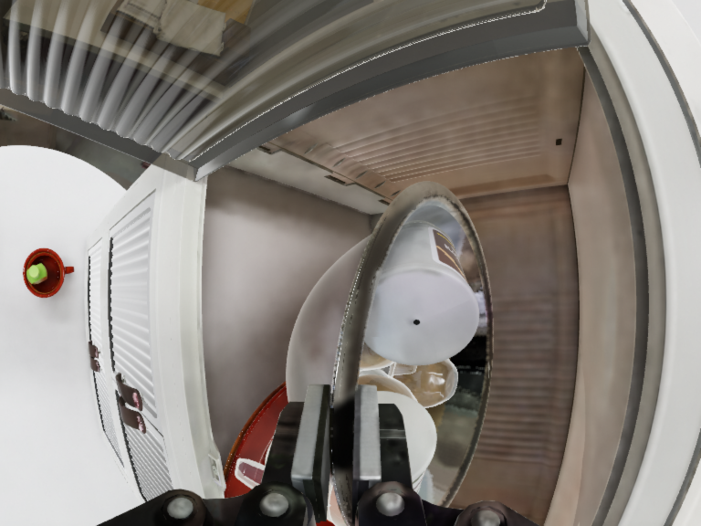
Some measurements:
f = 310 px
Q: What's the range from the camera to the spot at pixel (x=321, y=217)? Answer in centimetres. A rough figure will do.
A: 34 cm.
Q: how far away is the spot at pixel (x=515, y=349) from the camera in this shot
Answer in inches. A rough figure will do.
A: 12 in.
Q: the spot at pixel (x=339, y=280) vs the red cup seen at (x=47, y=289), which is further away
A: The red cup seen at (x=47, y=289).
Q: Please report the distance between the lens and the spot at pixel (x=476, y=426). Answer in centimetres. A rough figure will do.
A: 20 cm.
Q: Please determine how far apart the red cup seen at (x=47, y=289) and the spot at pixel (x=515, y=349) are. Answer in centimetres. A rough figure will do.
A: 82 cm.
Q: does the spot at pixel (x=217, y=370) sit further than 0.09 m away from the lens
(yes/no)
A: Yes.
